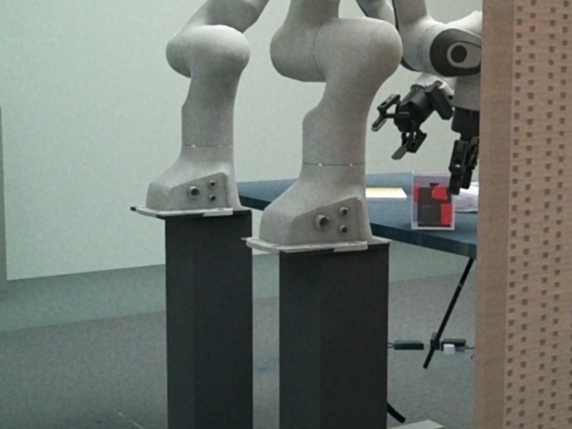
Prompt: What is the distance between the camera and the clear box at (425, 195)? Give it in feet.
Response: around 6.8 feet

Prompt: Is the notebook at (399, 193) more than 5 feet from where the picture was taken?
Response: yes

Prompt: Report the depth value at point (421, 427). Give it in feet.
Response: around 10.0 feet

